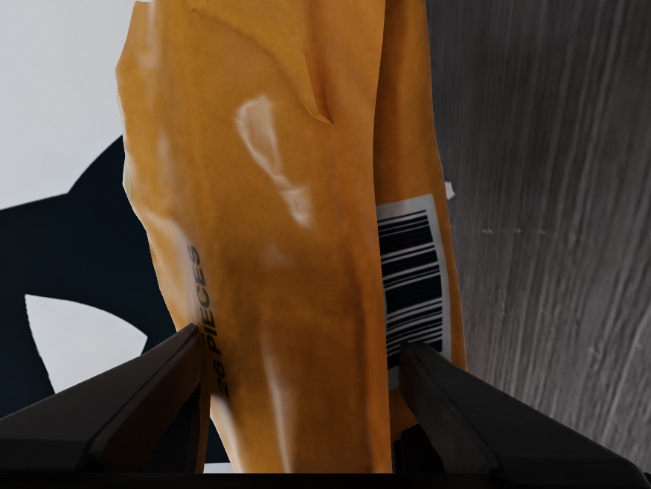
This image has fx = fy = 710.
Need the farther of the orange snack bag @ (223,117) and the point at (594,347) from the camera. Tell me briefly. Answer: The point at (594,347) lies farther out.
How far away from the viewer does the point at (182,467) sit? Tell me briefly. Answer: Looks like 13.9 centimetres.
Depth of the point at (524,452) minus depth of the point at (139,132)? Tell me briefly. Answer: My estimate is -5.2 centimetres.
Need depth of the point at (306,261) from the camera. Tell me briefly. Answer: Its depth is about 13.3 centimetres.
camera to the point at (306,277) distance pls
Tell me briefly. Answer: It's 13.5 centimetres away.
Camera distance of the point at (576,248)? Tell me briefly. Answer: The camera is 22.7 centimetres from the point at (576,248).
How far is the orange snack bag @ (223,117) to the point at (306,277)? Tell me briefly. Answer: Roughly 3.4 centimetres in a straight line.
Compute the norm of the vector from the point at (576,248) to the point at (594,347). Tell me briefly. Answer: Around 3.4 centimetres.
